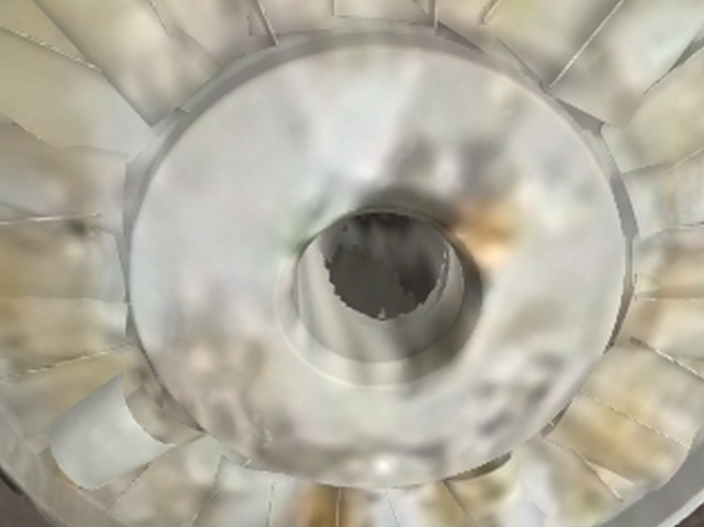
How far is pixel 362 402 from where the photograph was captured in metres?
0.099

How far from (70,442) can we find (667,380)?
89 millimetres

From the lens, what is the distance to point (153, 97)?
0.081 metres

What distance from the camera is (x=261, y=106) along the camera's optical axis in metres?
0.081

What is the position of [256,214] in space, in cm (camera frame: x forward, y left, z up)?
(8.7, 1.1, 0.6)

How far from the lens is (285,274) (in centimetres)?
9.2

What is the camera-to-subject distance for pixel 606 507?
0.116 metres

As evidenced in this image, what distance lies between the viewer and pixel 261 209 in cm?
8.7

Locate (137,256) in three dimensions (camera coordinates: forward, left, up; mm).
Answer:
(89, 26, 1)

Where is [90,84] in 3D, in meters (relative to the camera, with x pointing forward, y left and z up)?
(0.083, 0.031, 0.022)

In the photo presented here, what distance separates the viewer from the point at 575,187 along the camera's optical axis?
0.086 m

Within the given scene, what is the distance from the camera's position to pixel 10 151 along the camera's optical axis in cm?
8.4

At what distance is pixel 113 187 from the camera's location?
0.287 feet

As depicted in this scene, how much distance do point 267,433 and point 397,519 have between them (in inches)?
1.09

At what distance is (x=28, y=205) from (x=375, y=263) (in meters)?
0.060

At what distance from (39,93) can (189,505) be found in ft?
0.223
